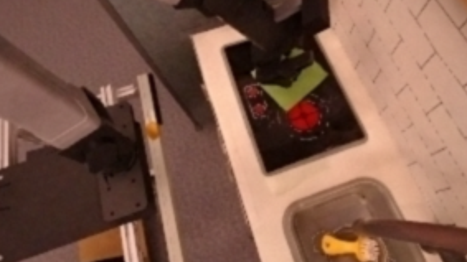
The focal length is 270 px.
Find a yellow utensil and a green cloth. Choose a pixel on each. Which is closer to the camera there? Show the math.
Yellow utensil: at (363, 247), depth ≈ 44.9 cm
Green cloth: at (301, 84), depth ≈ 50.5 cm
Depths: 44.9 < 50.5
Answer: yellow utensil
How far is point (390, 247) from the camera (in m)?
0.46
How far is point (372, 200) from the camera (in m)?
0.47
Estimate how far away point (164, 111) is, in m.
1.21
